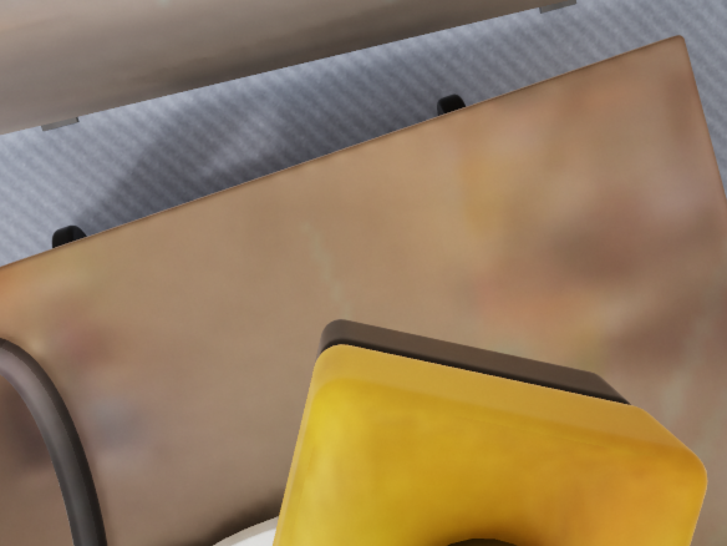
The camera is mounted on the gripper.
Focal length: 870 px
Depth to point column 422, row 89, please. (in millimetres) roughly 960 millimetres
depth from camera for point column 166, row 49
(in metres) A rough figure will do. roughly 0.60 metres
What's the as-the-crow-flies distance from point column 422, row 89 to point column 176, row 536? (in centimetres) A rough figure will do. roughly 65 centimetres
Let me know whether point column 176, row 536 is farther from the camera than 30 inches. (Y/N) N
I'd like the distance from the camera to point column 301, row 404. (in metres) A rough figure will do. roughly 0.41 metres
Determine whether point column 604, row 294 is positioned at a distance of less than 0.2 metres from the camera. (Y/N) N
